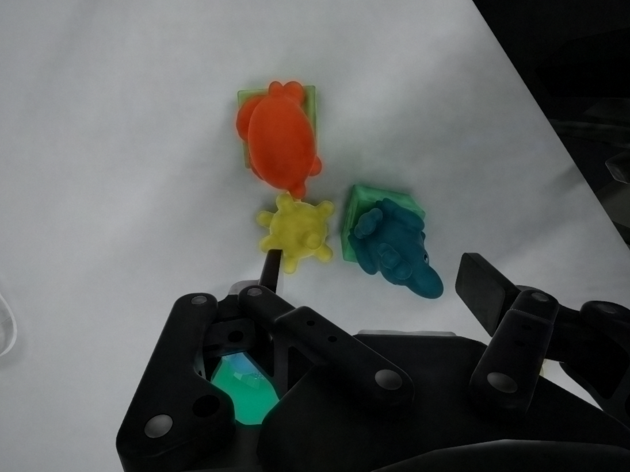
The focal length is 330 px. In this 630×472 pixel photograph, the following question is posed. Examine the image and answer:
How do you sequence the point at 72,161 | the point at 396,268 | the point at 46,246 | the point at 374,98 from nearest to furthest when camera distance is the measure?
the point at 396,268, the point at 374,98, the point at 72,161, the point at 46,246

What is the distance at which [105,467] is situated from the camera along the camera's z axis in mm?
482

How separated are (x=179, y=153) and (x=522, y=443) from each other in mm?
315

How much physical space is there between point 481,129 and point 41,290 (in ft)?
1.57

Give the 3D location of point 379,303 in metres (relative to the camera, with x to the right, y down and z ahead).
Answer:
(0.069, 0.074, 0.361)

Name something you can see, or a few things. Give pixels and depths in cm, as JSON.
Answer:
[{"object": "yellow toy", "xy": [291, 231], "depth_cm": 27.1}, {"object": "teal toy animal", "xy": [385, 248], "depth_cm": 21.2}, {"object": "red toy", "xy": [277, 122], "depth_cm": 16.7}]

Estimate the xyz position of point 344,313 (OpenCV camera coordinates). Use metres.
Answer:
(0.032, 0.087, 0.366)

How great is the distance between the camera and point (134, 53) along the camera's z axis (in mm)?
269

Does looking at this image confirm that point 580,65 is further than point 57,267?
Yes

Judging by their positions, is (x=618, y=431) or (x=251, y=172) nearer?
(x=618, y=431)

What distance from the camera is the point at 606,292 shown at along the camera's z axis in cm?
35.3

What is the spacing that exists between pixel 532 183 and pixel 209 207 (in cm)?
29.8

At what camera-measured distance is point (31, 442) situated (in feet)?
1.52

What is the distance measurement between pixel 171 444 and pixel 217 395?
0.01 m

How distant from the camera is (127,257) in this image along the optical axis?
34.1 cm

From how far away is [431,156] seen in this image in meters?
0.30

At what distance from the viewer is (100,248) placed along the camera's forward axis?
337 millimetres

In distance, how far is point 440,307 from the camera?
1.188 feet
